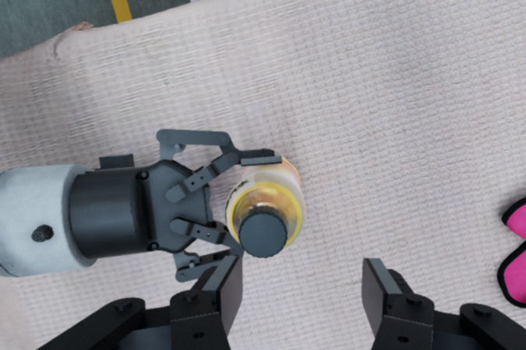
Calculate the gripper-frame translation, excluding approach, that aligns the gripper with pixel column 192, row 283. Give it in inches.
That's 5.7 inches left and 5.0 inches down.

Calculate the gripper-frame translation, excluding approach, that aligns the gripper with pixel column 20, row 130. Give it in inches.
That's 13.6 inches left and 2.8 inches up.

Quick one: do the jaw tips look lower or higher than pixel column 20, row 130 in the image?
The jaw tips are lower in the image.

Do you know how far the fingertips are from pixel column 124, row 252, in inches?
The fingertips are 7.5 inches from pixel column 124, row 252.

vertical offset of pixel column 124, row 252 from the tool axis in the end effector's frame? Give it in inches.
The gripper should go 1.2 inches down.

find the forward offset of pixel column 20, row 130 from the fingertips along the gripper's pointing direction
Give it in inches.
Pixel column 20, row 130 is 10.5 inches ahead.

